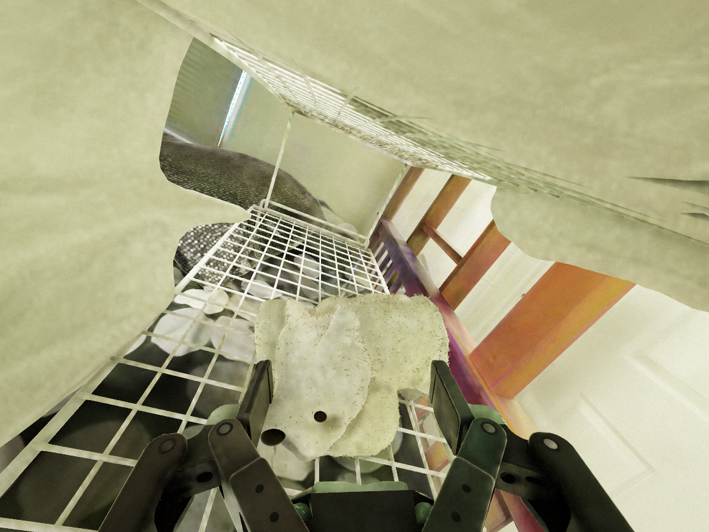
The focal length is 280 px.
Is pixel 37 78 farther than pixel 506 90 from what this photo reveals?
Yes

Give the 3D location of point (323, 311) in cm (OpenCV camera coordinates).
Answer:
(-2.3, 3.1, 19.8)

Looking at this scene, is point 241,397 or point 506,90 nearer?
point 506,90

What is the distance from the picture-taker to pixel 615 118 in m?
0.030

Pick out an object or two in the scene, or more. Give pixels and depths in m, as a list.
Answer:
- plush toy [355, 413]: 0.154 m
- wire shelf [391, 134]: 0.276 m

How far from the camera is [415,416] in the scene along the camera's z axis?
0.439 meters

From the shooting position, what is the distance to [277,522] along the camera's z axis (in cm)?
7.5

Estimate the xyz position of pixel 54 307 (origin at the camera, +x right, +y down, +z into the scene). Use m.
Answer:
(-0.102, 0.014, 0.090)

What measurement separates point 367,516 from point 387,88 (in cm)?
11.9

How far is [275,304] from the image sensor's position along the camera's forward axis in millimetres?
195

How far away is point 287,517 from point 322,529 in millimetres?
11

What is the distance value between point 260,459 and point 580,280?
17.33 inches

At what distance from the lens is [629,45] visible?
0.060ft

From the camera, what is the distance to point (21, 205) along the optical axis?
9.3 cm

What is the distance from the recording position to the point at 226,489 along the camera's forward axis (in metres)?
0.091

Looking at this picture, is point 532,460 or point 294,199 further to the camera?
point 294,199

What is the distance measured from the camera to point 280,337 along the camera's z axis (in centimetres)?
16.9

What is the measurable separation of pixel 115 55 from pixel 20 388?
131mm
